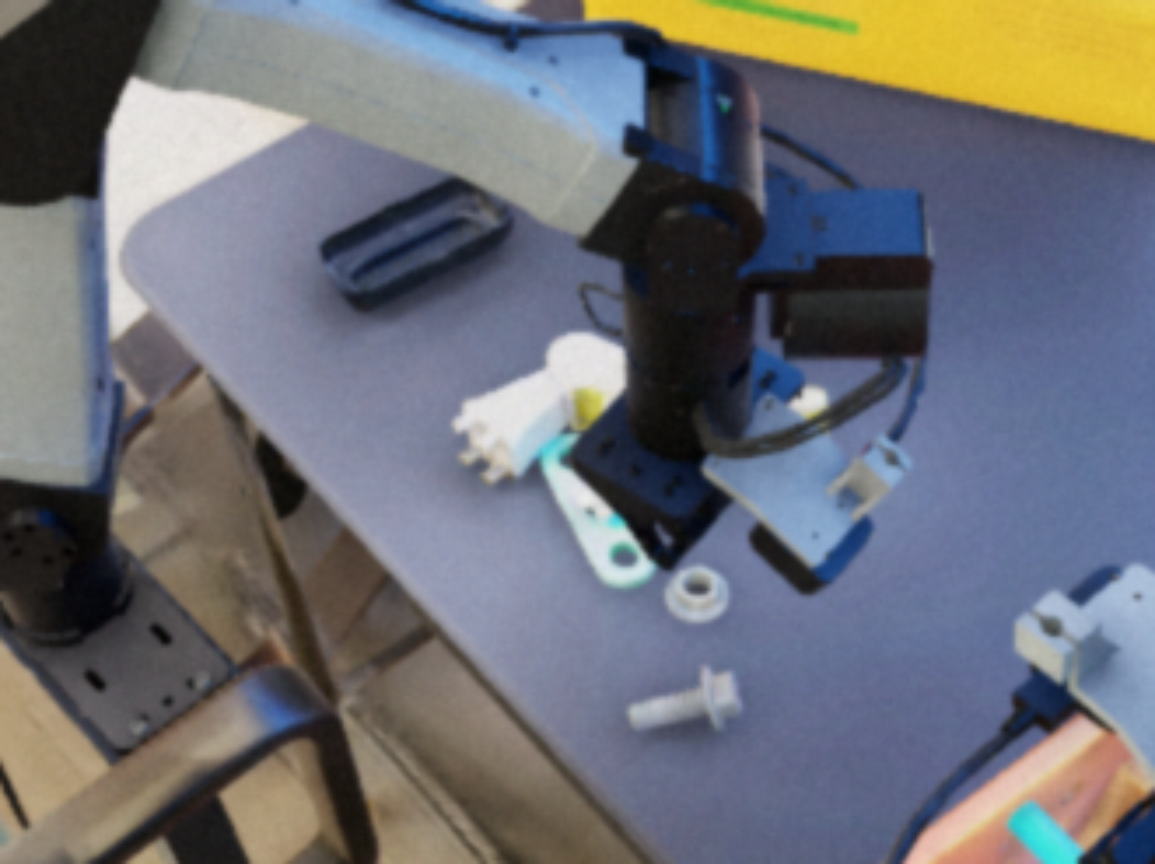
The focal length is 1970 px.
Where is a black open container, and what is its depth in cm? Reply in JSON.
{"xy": [421, 236], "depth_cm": 116.0}
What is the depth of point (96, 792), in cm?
94.6
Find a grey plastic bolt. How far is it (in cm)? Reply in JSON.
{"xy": [670, 708], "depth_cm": 97.5}
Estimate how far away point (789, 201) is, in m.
0.81
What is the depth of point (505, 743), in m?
1.77
